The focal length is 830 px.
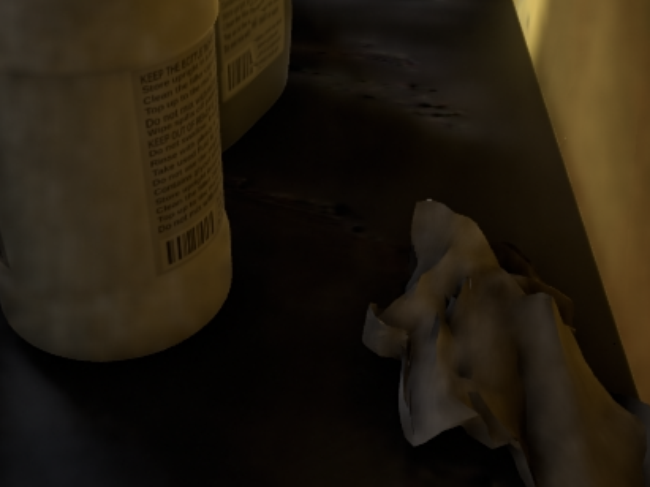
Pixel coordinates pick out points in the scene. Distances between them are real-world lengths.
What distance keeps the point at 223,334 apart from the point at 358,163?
0.12 metres

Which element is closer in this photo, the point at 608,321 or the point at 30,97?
the point at 30,97

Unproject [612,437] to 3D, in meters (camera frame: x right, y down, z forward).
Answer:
(0.081, 0.055, 0.229)

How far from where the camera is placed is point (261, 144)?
380mm

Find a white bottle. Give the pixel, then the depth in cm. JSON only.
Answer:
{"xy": [65, 158], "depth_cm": 22.1}

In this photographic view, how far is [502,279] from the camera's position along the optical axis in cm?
25.5

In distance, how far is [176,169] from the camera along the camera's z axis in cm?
23.8

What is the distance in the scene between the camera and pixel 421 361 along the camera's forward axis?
0.25 meters

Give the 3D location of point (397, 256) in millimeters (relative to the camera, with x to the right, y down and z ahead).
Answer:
(28, 5, 318)

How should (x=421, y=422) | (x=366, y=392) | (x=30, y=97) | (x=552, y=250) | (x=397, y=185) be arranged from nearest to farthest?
(x=30, y=97)
(x=421, y=422)
(x=366, y=392)
(x=552, y=250)
(x=397, y=185)

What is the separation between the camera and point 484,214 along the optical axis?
1.122ft

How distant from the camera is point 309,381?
0.27 m

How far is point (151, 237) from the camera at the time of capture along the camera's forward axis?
0.24 meters

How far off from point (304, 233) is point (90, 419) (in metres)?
0.11

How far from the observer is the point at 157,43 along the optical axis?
0.21 m

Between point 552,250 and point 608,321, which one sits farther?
point 552,250

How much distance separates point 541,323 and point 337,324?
0.07 metres

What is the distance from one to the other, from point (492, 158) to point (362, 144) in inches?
2.36
